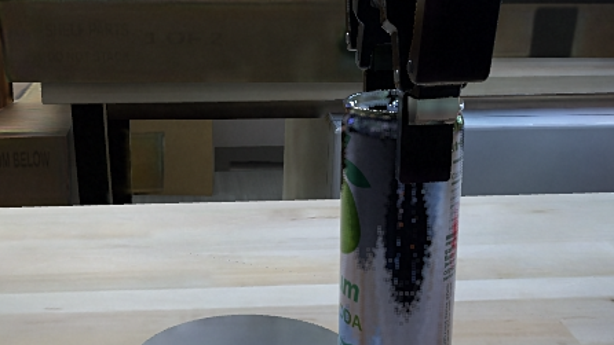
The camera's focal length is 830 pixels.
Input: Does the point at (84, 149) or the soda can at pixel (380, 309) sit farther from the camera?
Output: point at (84, 149)
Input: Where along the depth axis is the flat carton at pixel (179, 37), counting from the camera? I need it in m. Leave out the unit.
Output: 1.31
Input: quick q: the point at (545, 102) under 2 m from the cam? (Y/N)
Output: Y
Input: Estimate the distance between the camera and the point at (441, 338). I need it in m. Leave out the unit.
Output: 0.38
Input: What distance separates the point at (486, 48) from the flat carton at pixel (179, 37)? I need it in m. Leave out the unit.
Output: 1.05
